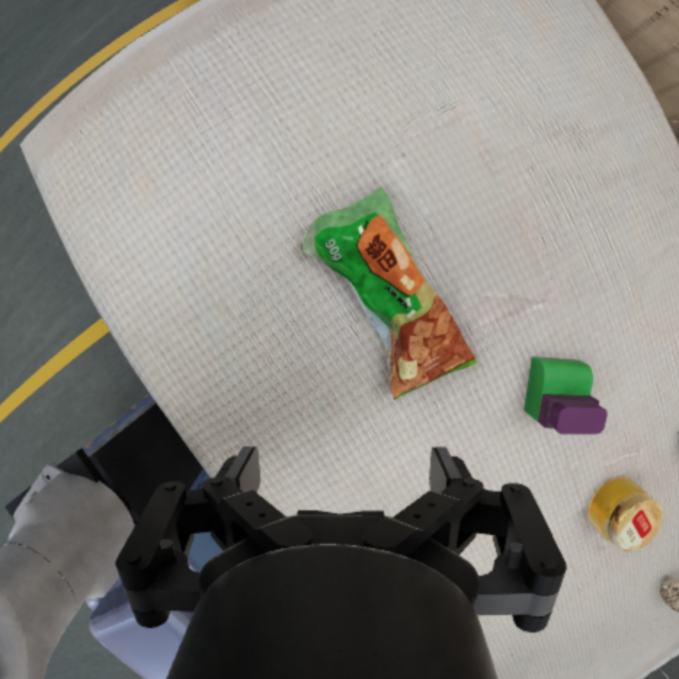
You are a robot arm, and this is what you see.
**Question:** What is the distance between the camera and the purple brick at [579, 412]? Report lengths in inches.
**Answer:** I'd estimate 14.2 in.

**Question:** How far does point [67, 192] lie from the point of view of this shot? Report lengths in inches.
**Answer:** Roughly 15.8 in from the viewpoint.

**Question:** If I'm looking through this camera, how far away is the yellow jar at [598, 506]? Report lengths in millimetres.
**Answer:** 437 mm from the camera.

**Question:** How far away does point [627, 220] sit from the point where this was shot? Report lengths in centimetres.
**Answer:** About 40.5 cm from the camera.

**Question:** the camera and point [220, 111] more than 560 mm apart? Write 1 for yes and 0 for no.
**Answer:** 0

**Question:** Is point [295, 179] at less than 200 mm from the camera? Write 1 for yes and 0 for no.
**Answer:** 0

